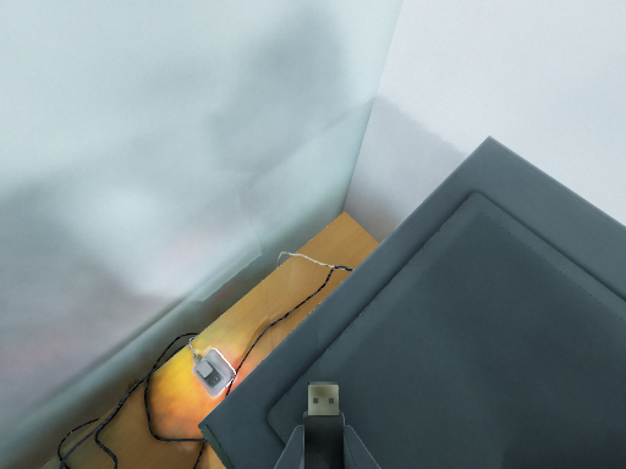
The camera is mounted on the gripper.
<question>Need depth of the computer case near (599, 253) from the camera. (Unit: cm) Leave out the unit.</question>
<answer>17.6</answer>
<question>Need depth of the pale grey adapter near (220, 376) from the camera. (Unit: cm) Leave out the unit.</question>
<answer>44.0</answer>
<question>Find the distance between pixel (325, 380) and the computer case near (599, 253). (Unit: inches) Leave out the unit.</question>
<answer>7.9</answer>
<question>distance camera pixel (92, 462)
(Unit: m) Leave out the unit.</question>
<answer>0.418</answer>
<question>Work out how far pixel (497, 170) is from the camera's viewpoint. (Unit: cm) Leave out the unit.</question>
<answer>20.0</answer>
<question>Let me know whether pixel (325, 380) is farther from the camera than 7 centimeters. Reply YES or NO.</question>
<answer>YES.</answer>
